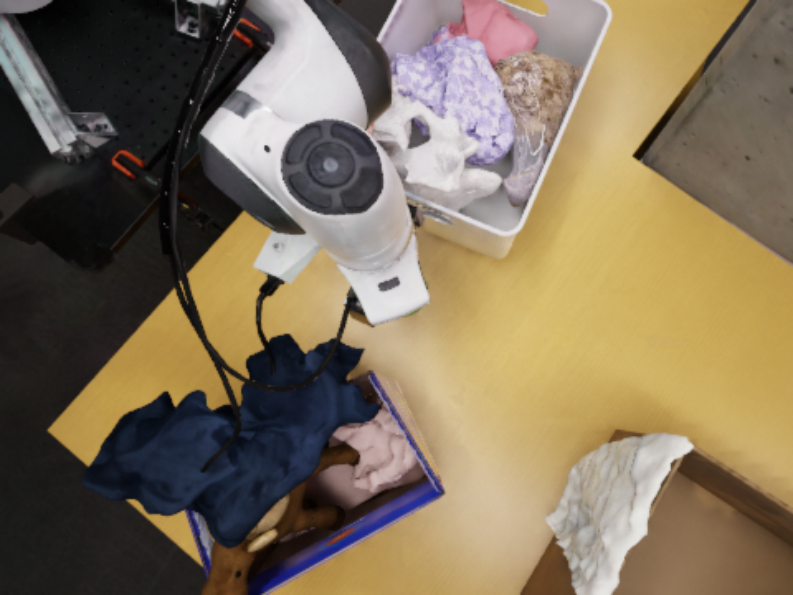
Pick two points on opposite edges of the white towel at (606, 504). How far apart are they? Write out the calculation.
True size ≈ 17.7 cm
Edge pixels: (571, 570), (644, 434)
Apparent size = √((644 − 571)² + (570 − 434)²) = 154 px
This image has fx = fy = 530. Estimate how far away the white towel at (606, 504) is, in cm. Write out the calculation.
Depth = focal length × true size / apparent size = 530 × 17.7 / 154 = 60.9 cm
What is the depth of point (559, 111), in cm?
78.6
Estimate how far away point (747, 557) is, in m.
0.77
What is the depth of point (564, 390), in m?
0.81
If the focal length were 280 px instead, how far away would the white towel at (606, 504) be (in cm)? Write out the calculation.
Depth = focal length × true size / apparent size = 280 × 17.7 / 154 = 32.2 cm
